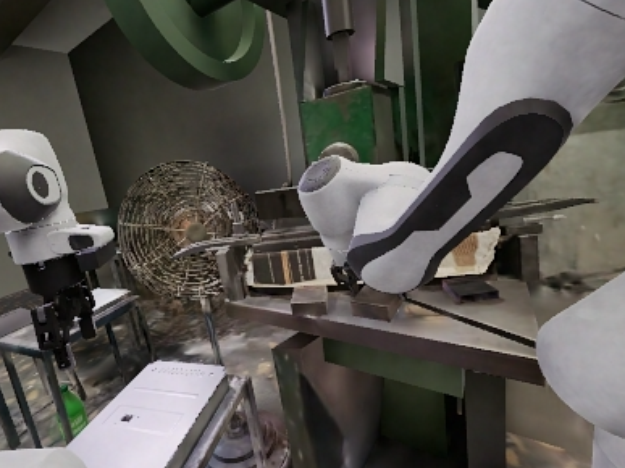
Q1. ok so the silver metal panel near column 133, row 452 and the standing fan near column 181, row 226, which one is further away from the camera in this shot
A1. The standing fan

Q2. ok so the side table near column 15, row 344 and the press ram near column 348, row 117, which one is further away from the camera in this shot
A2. The side table

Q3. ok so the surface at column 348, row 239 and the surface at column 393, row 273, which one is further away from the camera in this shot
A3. The surface at column 348, row 239

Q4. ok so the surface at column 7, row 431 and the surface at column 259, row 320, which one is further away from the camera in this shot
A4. The surface at column 7, row 431

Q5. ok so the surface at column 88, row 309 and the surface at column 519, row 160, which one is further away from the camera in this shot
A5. The surface at column 88, row 309

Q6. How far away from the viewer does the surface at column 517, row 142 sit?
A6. 261 millimetres

